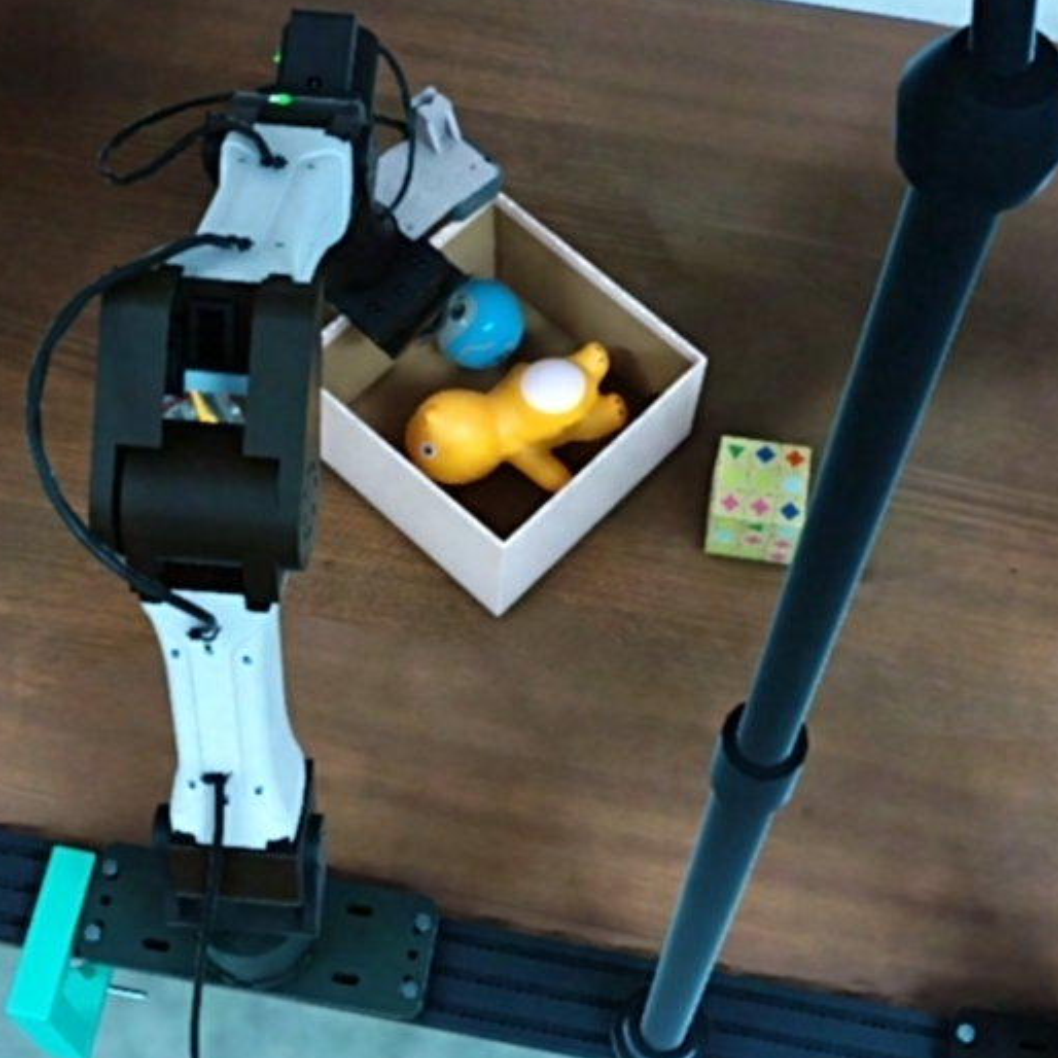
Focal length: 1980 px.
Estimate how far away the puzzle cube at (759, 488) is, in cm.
128.0
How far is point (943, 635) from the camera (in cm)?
125.1
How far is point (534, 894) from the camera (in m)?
1.177
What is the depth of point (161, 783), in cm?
120.7
